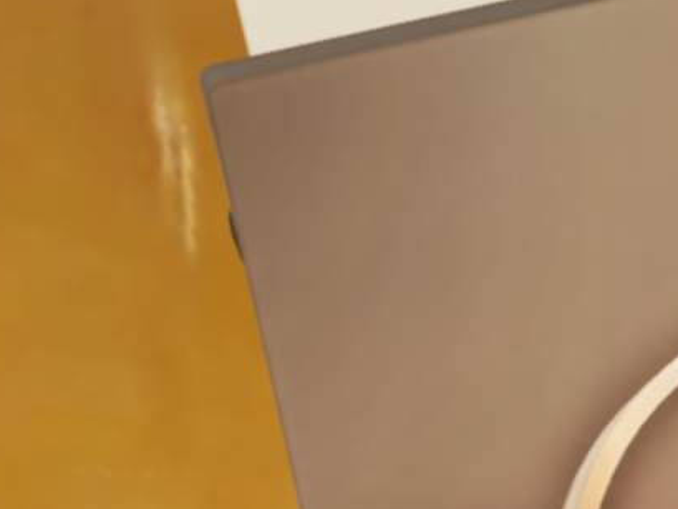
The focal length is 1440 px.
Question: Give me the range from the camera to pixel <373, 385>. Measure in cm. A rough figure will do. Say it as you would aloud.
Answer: twenty-five centimetres

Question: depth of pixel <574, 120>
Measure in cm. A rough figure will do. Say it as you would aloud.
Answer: twenty-six centimetres

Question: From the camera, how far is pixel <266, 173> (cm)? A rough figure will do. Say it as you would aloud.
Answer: twenty-seven centimetres

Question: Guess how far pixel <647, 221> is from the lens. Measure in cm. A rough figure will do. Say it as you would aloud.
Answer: twenty-six centimetres

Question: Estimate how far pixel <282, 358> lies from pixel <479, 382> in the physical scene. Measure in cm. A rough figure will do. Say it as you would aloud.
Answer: four centimetres

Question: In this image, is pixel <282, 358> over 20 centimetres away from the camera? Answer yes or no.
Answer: yes

